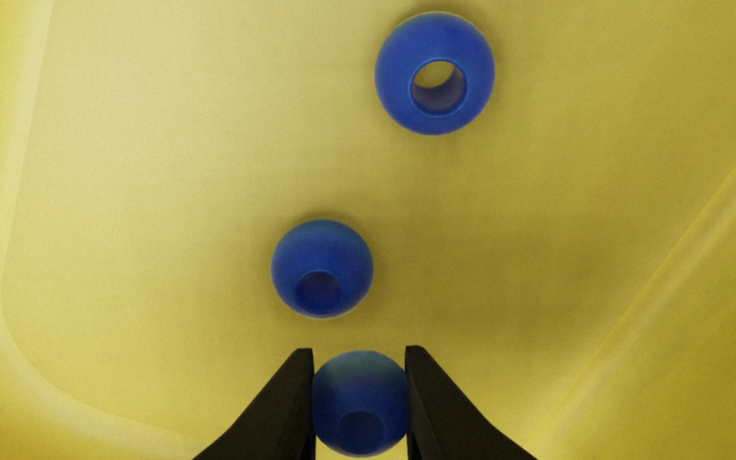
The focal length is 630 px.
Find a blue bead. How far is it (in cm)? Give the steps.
Location: (346, 403)
Edge pixels: (360, 349), (360, 457)
Apparent span = 457 − 349 = 108 px
True span ≈ 1.8 cm
Distance from the camera = focal length × true span / apparent span = 630 × 1.8 / 108 = 10.5 cm
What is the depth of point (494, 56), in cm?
10.6
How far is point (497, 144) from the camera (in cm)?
11.3
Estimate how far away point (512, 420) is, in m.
0.145
